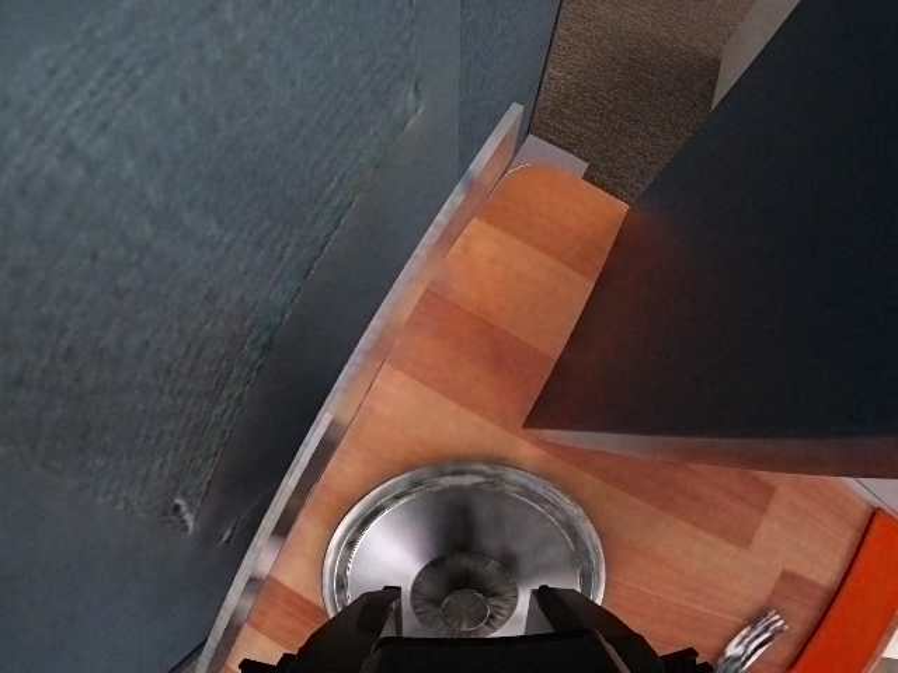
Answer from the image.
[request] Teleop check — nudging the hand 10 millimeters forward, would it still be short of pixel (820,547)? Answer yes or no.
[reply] Yes
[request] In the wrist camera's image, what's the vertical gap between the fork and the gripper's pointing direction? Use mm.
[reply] Move 52 millimeters down.
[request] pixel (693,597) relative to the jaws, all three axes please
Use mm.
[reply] 90 millimeters to the right, 19 millimeters down and 22 millimeters forward in the hand's frame.
